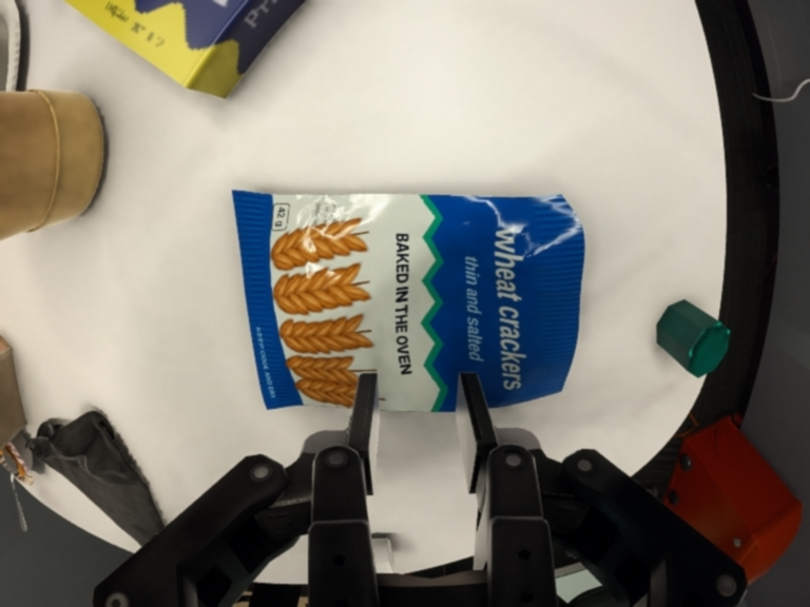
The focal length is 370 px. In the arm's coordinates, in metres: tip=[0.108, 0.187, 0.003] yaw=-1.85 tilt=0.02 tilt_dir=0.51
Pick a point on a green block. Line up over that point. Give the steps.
Green block: at (704, 340)
Going straight down, the gripper lands at: (416, 324)
Offset right in the picture ≈ 0.174 m
Offset up in the picture ≈ -0.005 m
Picture right, in the arm's axes = (cos(yaw), sin(yaw)) = (cos(-1.85), sin(-1.85)) = (-0.276, -0.961)
Picture up, in the arm's axes = (-sin(yaw), cos(yaw)) = (0.961, -0.276)
Move = offset right · picture right + offset up · picture up = 0.174 · (-0.276, -0.961) + (-0.005) · (0.961, -0.276) = (-0.053, -0.166) m
Target = tip + move = (0.108, 0.187) + (-0.053, -0.166) = (0.055, 0.021) m
Distance to move = √((-0.053)² + (-0.166)²) = 0.174 m
Lined up already (within 0.02 m)? 0.174 ≥ 0.02, so no
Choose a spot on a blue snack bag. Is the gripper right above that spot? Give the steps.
Blue snack bag: at (493, 271)
Going straight down, the gripper lands at: (416, 324)
Offset right in the picture ≈ 0.032 m
Offset up in the picture ≈ 0.034 m
Picture right, in the arm's axes = (cos(yaw), sin(yaw)) = (cos(-1.85), sin(-1.85)) = (-0.276, -0.961)
Picture up, in the arm's axes = (-sin(yaw), cos(yaw)) = (0.961, -0.276)
Move = offset right · picture right + offset up · picture up = 0.032 · (-0.276, -0.961) + 0.034 · (0.961, -0.276) = (0.024, -0.040) m
Target = tip + move = (0.108, 0.187) + (0.024, -0.040) = (0.132, 0.147) m
Distance to move = √(0.024² + (-0.040)²) = 0.047 m
Lined up (within 0.02 m)? 0.047 ≥ 0.02, so no
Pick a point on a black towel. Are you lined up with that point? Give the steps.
Black towel: at (95, 450)
Going straight down, the gripper lands at: (416, 324)
Offset right in the picture ≈ -0.298 m
Offset up in the picture ≈ -0.141 m
Picture right, in the arm's axes = (cos(yaw), sin(yaw)) = (cos(-1.85), sin(-1.85)) = (-0.276, -0.961)
Picture up, in the arm's axes = (-sin(yaw), cos(yaw)) = (0.961, -0.276)
Move = offset right · picture right + offset up · picture up = -0.298 · (-0.276, -0.961) + (-0.141) · (0.961, -0.276) = (-0.053, 0.325) m
Target = tip + move = (0.108, 0.187) + (-0.053, 0.325) = (0.055, 0.512) m
Distance to move = √((-0.053)² + 0.325²) = 0.329 m
Lined up (within 0.02 m)? 0.329 ≥ 0.02, so no
